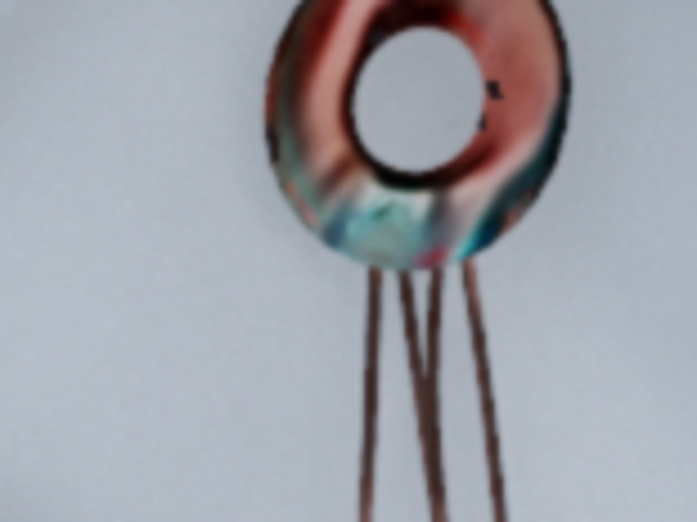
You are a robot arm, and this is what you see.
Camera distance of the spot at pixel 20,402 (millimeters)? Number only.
198
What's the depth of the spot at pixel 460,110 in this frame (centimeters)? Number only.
19.2
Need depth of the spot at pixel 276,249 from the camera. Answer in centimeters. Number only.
19.4
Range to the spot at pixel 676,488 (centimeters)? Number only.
19.7
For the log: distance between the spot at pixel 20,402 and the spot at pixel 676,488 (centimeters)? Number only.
6.6
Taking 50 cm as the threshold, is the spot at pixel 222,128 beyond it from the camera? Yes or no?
no
